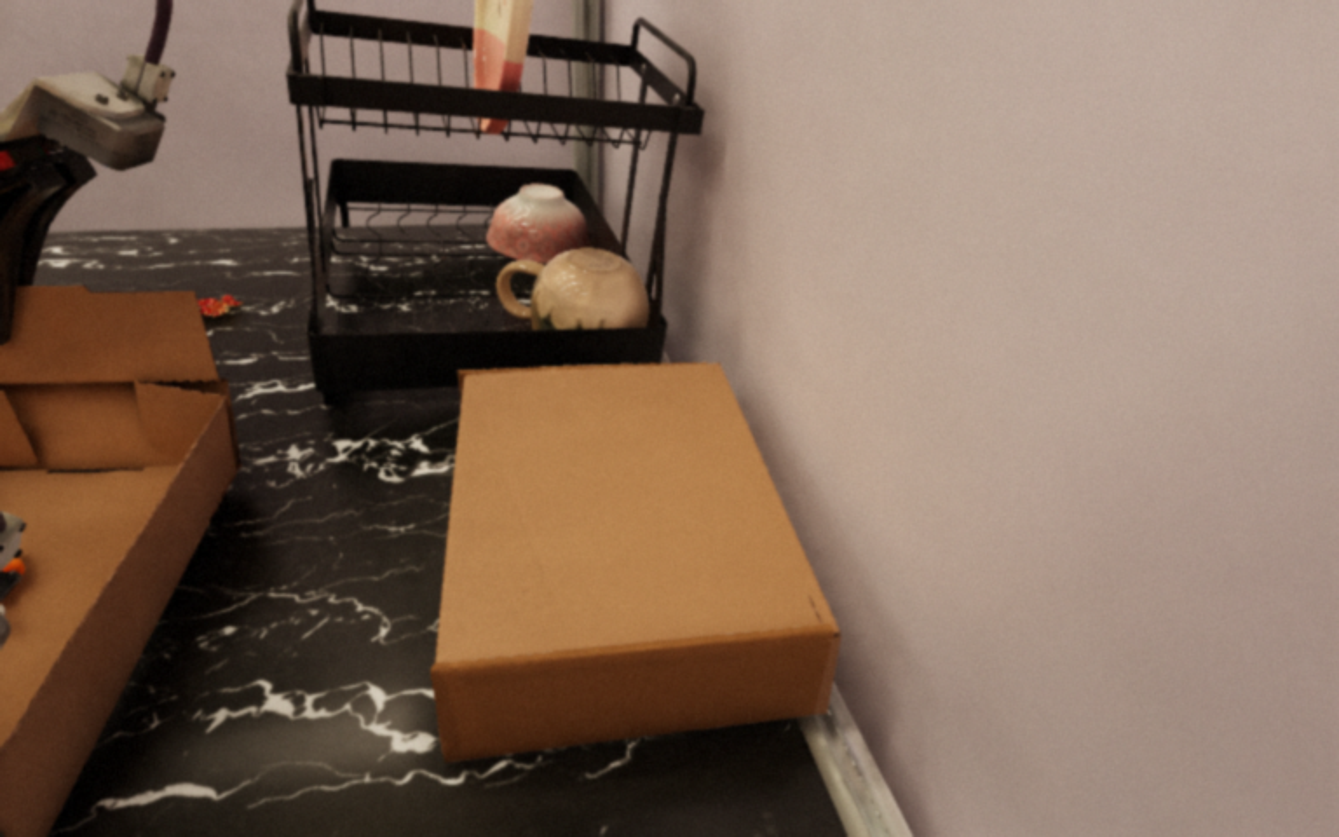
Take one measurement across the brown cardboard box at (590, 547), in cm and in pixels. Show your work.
Actual span ~ 18.3 cm
Endpoints: (444, 567), (791, 522)
Span in pixels = sqrt((791 - 444)**2 + (567 - 522)**2) = 350 px
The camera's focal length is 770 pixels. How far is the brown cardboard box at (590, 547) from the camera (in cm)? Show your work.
Depth = focal length * actual span / span in pixels = 770 * 18.3 / 350 = 40.3 cm
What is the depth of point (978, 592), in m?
0.326
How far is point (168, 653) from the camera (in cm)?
39.7
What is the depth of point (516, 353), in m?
0.613
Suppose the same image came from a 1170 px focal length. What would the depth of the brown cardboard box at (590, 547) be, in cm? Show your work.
Depth = focal length * actual span / span in pixels = 1170 * 18.3 / 350 = 61.2 cm
